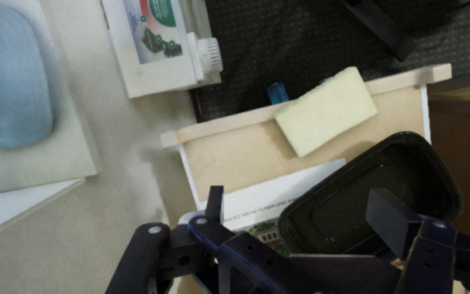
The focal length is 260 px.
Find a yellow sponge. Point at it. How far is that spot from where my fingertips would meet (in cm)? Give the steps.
Where the fingertips would meet: pixel (291, 192), depth ≈ 16.8 cm
Yellow sponge: pixel (340, 112), depth ≈ 33.2 cm
Ahead = object depth - fingertip depth = 33.2 - 16.8 = 16.4 cm
Right of the fingertips ≈ 9.8 cm
Down from the fingertips ≈ -7.4 cm
Total distance = √(ahead² + right² + down²) = √(16.4² + 9.8² + (-7.4)²) = 20.5 cm
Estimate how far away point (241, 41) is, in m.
1.001
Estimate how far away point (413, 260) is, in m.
0.081
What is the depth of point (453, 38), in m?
0.961
